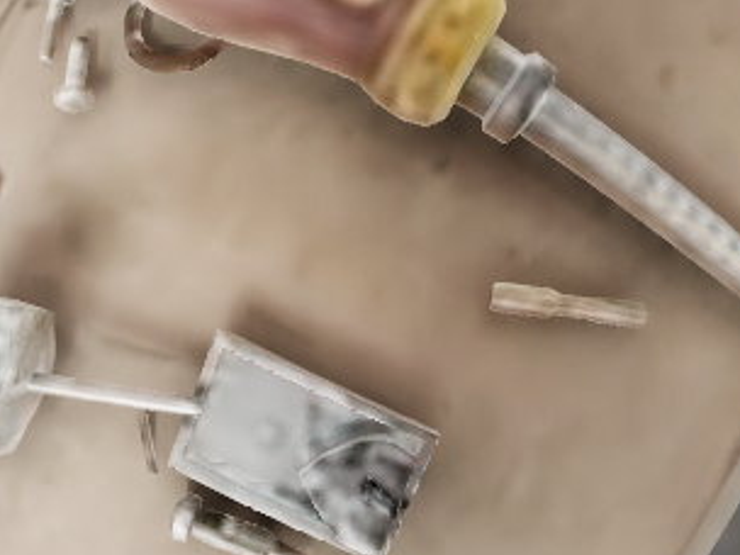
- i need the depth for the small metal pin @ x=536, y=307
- approximately 9.9 centimetres
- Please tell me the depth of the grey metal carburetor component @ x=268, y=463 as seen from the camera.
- approximately 9.7 centimetres
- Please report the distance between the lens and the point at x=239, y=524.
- approximately 9.6 centimetres
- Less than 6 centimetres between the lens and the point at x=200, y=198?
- no
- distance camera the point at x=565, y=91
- approximately 10.9 centimetres
